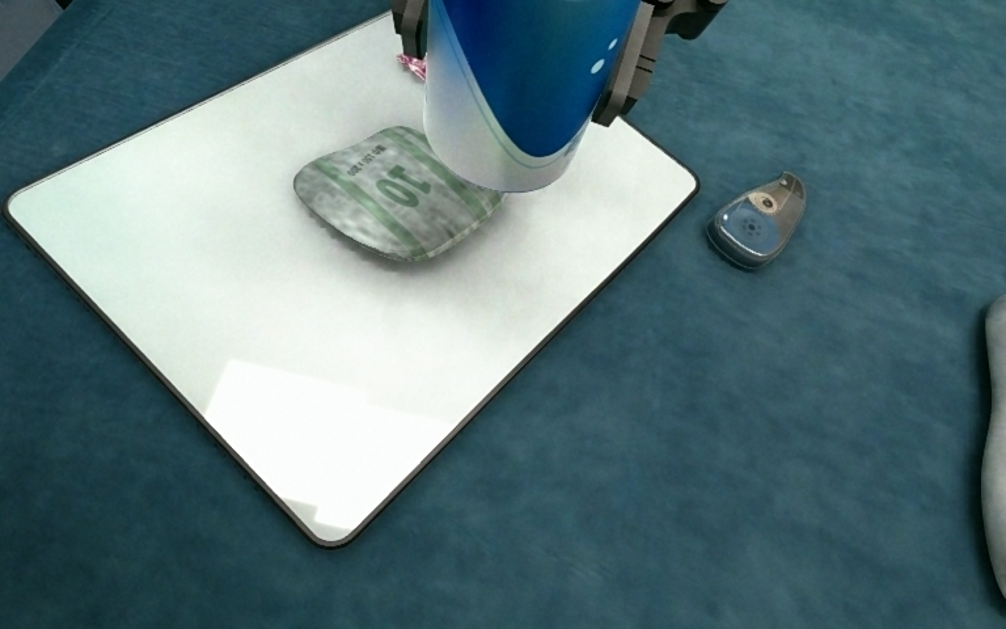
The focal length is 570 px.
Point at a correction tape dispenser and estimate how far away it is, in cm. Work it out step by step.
Position in the image: (766, 224)
Edge pixels: (740, 195), (787, 242)
Size in the image = sqrt((787 - 740)**2 + (242 - 195)**2) = 66 px
Real size ~ 3.9 cm
Depth = focal length * real size / size in the image = 570 * 3.9 / 66 = 33.7 cm
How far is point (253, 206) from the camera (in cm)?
29.2
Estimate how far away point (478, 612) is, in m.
0.235
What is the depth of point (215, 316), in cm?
26.3
